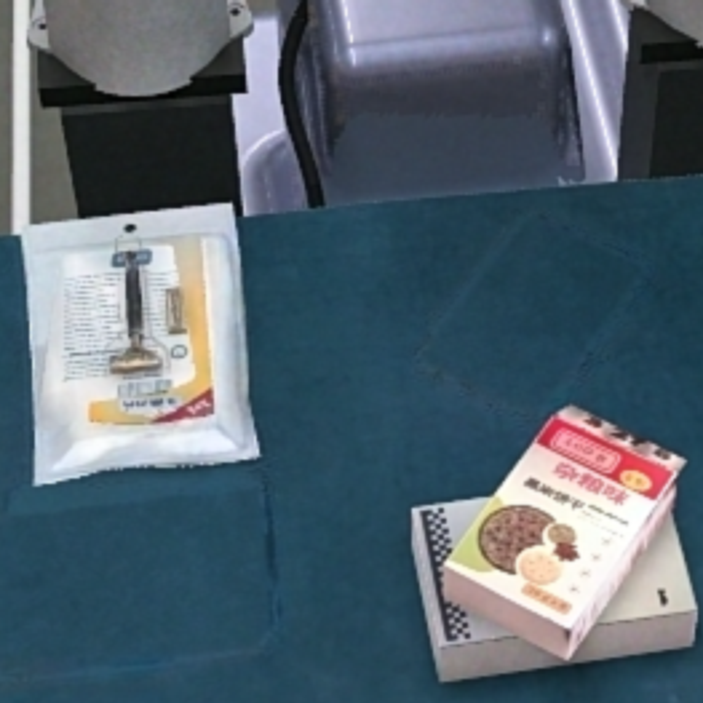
1. i wonder if the white plastic packet is wider than 7 cm
Write 1 for yes and 0 for no.
1
2. What's the camera depth reading for the razor blister pack at 129,348? Reply in plain English.
It's about 189 cm away.
